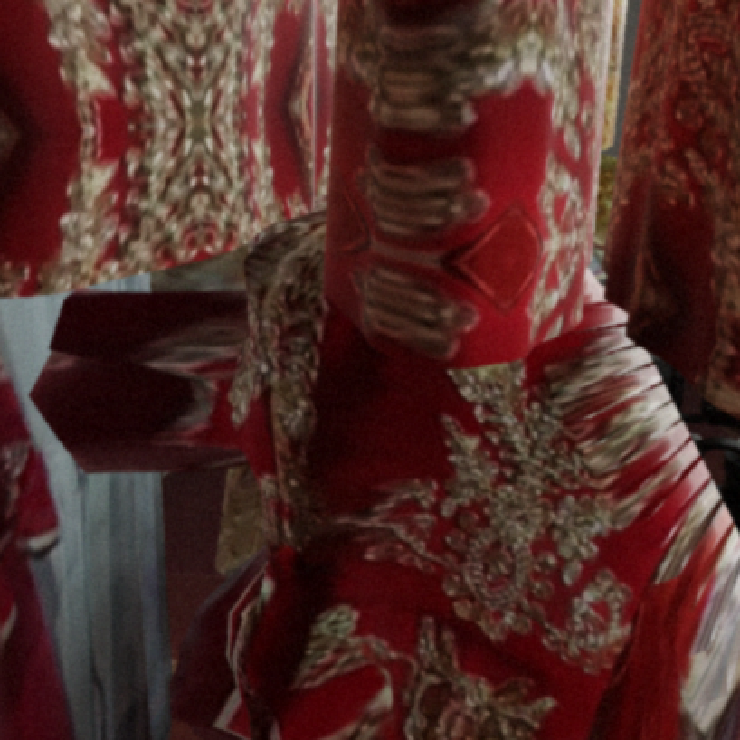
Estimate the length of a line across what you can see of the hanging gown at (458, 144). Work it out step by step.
Real span ≈ 10.9 cm
Endpoints: (331, 137), (600, 152)
Apparent span = √((600 - 331)² + (152 - 137)²) = 269 px
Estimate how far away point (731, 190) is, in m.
0.377
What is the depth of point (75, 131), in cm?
35.1
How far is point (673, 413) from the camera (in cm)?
61.1
